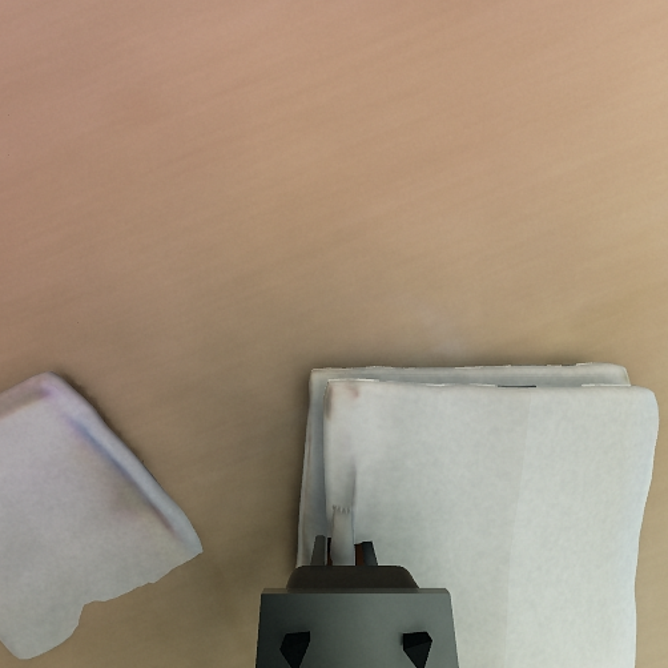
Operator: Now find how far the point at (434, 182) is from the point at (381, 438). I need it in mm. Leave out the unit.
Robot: 137
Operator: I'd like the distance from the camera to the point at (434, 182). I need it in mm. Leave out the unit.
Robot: 162
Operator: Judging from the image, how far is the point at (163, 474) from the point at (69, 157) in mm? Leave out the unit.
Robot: 184
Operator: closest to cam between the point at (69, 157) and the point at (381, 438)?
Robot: point at (381, 438)
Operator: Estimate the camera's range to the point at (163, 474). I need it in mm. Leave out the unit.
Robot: 170
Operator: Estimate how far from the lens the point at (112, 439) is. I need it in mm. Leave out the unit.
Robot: 161
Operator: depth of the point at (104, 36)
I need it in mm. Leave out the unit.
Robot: 163
